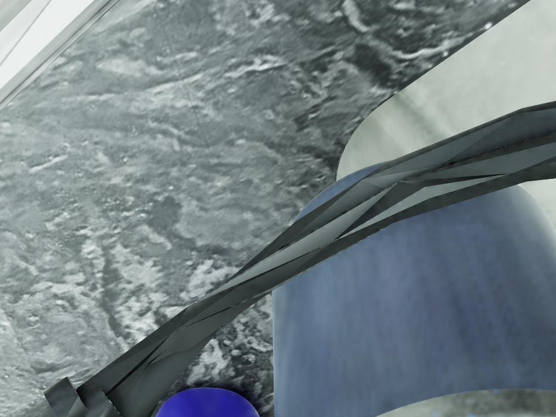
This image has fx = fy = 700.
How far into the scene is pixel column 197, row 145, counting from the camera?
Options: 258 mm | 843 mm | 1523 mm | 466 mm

258 mm

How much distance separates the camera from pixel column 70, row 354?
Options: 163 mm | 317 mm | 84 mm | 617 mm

317 mm

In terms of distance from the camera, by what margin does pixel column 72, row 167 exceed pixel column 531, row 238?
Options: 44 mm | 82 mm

82 mm

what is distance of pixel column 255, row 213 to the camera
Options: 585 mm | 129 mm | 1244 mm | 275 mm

275 mm

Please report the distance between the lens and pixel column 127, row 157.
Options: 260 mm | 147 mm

260 mm

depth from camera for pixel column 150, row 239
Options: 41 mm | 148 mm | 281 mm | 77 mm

281 mm

